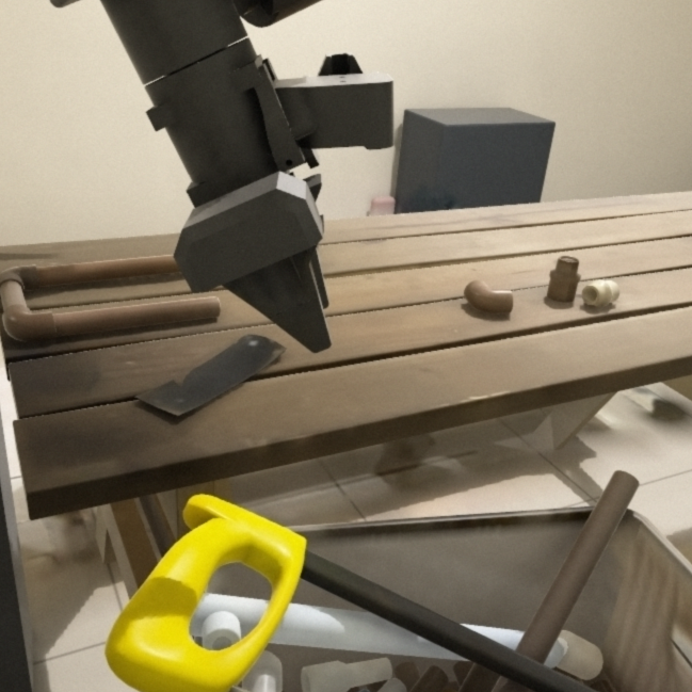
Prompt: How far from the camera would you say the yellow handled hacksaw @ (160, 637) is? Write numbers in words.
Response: thirty-nine centimetres

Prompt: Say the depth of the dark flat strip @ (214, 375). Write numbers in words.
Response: sixty-five centimetres

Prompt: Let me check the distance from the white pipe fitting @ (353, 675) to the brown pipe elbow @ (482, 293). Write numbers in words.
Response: forty centimetres

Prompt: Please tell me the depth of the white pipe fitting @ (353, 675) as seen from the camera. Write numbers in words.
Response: fifty-nine centimetres

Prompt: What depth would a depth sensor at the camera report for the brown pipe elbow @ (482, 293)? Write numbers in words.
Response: eighty-one centimetres

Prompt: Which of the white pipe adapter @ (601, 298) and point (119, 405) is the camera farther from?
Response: the white pipe adapter @ (601, 298)

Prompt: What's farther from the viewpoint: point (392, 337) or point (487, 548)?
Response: point (392, 337)

